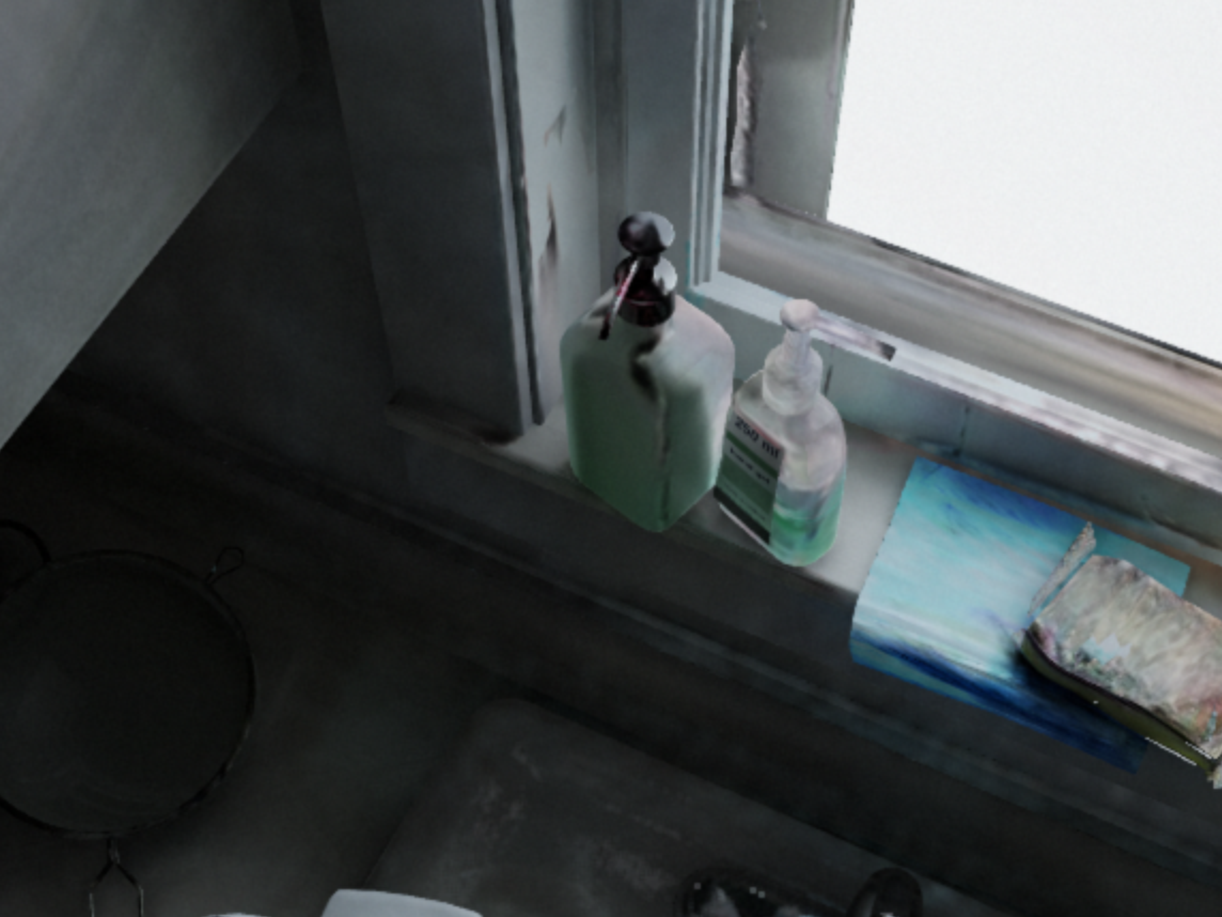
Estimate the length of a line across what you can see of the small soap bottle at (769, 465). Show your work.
True span ~ 6.8 cm
Edges: (720, 458), (845, 478)
Apparent span = sqrt((845 - 720)**2 + (478 - 458)**2) = 127 px
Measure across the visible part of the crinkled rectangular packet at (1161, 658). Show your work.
True span ~ 7.1 cm
Edges: (1120, 722), (1196, 606)
Apparent span = sqrt((1196 - 1120)**2 + (722 - 606)**2) = 139 px
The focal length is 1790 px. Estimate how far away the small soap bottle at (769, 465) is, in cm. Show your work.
Depth = focal length * true span / apparent span = 1790 * 6.8 / 127 = 95.8 cm
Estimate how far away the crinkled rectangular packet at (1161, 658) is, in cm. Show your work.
Depth = focal length * true span / apparent span = 1790 * 7.1 / 139 = 91.4 cm
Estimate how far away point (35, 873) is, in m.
1.177
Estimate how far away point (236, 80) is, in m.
0.812
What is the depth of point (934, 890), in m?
1.143
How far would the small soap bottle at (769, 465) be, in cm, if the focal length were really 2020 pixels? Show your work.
Depth = focal length * true span / apparent span = 2020 * 6.8 / 127 = 108.2 cm
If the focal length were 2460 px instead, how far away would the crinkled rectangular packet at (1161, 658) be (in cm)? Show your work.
Depth = focal length * true span / apparent span = 2460 * 7.1 / 139 = 125.7 cm
